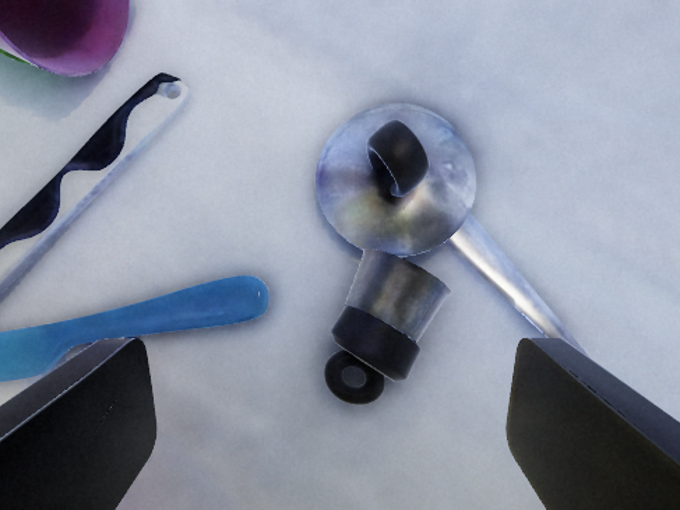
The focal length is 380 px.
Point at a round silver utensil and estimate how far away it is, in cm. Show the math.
Position in the image: (422, 186)
Edges: (340, 125), (451, 236)
Apparent span = sqrt((451 - 340)^2 + (236 - 125)^2) = 157 px
Physical span: about 7.7 cm
Distance from the camera = focal length * physical span / apparent span = 380 * 7.7 / 157 = 18.6 cm
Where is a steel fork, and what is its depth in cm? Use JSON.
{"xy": [489, 260], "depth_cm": 18.7}
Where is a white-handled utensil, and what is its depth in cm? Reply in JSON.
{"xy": [84, 175], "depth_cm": 18.5}
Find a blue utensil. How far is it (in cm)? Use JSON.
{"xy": [215, 306], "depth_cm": 17.6}
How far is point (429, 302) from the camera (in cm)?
15.4
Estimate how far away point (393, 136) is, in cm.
15.0
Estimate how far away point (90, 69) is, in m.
0.194
